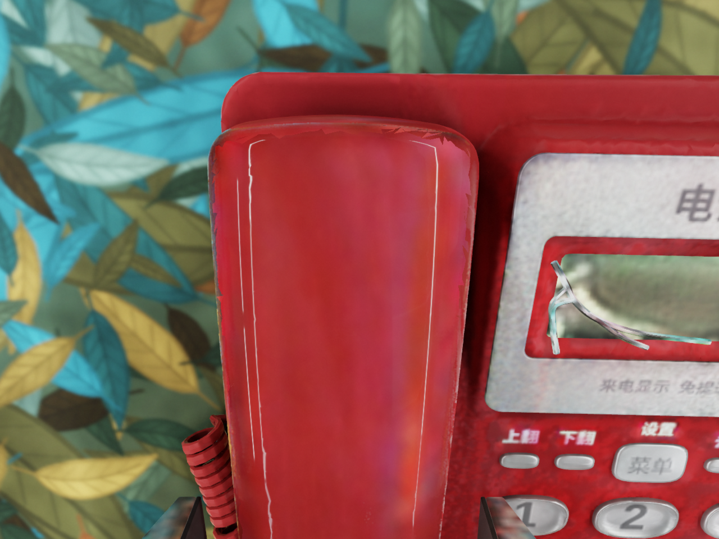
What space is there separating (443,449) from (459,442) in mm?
40

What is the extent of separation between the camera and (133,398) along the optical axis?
199 mm

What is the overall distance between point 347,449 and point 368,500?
12 mm

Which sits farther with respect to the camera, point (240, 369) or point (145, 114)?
point (145, 114)

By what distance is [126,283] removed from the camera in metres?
0.189

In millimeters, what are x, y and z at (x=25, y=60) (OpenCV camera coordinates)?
(-101, -63, 171)

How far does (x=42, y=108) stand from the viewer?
0.573 feet

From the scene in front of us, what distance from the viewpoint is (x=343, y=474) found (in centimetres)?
10.7

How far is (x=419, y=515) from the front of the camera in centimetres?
11.3

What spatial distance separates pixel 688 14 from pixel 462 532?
0.166m

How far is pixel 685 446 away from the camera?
0.148 meters

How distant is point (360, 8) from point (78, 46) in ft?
0.281

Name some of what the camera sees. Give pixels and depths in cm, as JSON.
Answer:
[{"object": "red telephone handset", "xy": [372, 307], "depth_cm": 10.0}]

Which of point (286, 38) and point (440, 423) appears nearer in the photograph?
point (440, 423)

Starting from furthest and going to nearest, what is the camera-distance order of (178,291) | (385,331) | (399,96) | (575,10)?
(178,291) → (575,10) → (399,96) → (385,331)

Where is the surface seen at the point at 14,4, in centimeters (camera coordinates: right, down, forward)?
(-10.2, -7.8, 16.8)

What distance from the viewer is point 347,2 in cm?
16.8

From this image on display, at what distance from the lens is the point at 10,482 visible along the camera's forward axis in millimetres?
207
